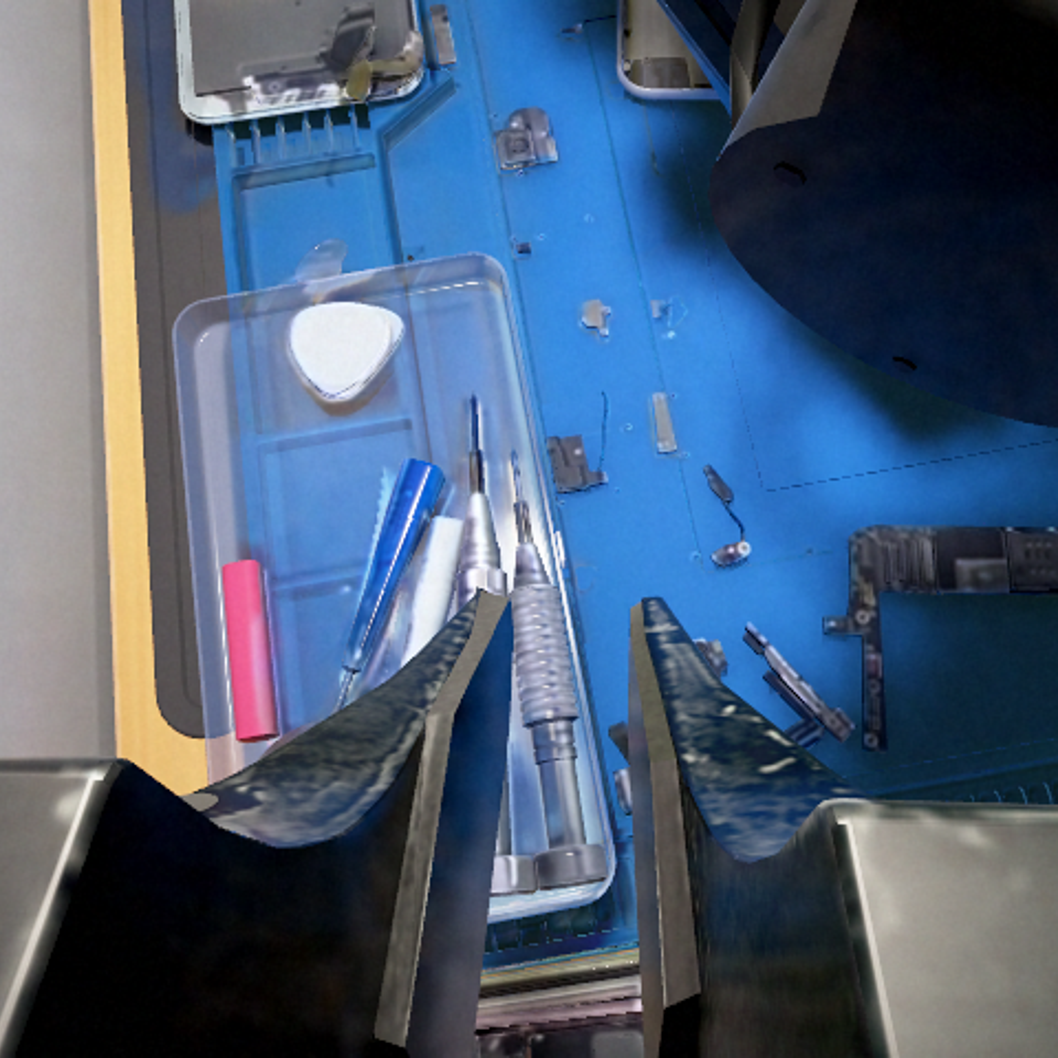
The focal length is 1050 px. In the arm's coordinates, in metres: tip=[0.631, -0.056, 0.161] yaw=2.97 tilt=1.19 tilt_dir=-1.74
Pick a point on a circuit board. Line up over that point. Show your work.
Circuit board: at (977, 549)
Where the gripper would land: (582, 696)
Gap right in the picture ≈ 0.106 m
Gap up in the picture ≈ 0.044 m
Picture right, in the arm's axes = (cos(yaw), sin(yaw)) = (cos(2.97), sin(2.97)) = (-0.985, 0.171)
Picture up, in the arm's axes = (-sin(yaw), cos(yaw)) = (-0.171, -0.985)
Move = gap right × picture right + gap up × picture up = 0.106 × (-0.985, 0.171) + 0.044 × (-0.171, -0.985) = (-0.112, -0.025) m
New position = tip + move = (0.631, -0.056) + (-0.112, -0.025) = (0.519, -0.081) m
Length of the move = √((-0.112)² + (-0.025)²) = 0.115 m
Lined up already (within 0.02 m)? 0.115 ≥ 0.02, so no
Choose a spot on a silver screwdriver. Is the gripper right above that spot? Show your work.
Silver screwdriver: at (534, 677)
Where the gripper would land: (582, 696)
Gap right in the picture ≈ -0.012 m
Gap up in the picture ≈ 0.004 m
Picture right, in the arm's axes = (cos(yaw), sin(yaw)) = (cos(2.97), sin(2.97)) = (-0.985, 0.171)
Picture up, in the arm's axes = (-sin(yaw), cos(yaw)) = (-0.171, -0.985)
Move = gap right × picture right + gap up × picture up = -0.012 × (-0.985, 0.171) + 0.004 × (-0.171, -0.985) = (0.011, -0.006) m
New position = tip + move = (0.631, -0.056) + (0.011, -0.006) = (0.642, -0.062) m
Length of the move = √(0.011² + (-0.006)²) = 0.013 m
Lined up (within 0.02 m)? 0.013 < 0.02, so yes
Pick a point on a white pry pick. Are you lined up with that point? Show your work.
White pry pick: at (325, 351)
Where the gripper would land: (582, 696)
Gap right in the picture ≈ -0.075 m
Gap up in the picture ≈ 0.098 m
Picture right, in the arm's axes = (cos(yaw), sin(yaw)) = (cos(2.97), sin(2.97)) = (-0.985, 0.171)
Picture up, in the arm's axes = (-sin(yaw), cos(yaw)) = (-0.171, -0.985)
Move = gap right × picture right + gap up × picture up = -0.075 × (-0.985, 0.171) + 0.098 × (-0.171, -0.985) = (0.057, -0.109) m
New position = tip + move = (0.631, -0.056) + (0.057, -0.109) = (0.688, -0.165) m
Length of the move = √(0.057² + (-0.109)²) = 0.123 m
Lined up (within 0.02 m)? 0.123 ≥ 0.02, so no
